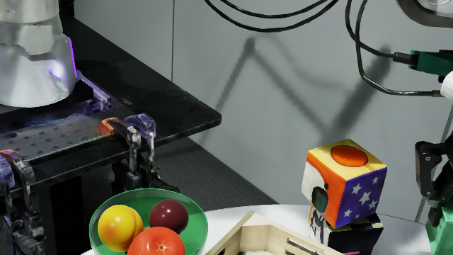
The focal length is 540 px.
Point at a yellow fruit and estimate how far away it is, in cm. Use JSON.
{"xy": [125, 225], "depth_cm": 67.7}
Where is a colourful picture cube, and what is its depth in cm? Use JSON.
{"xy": [347, 193], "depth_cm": 68.4}
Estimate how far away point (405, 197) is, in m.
1.571
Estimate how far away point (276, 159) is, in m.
1.970
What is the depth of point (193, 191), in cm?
207.2
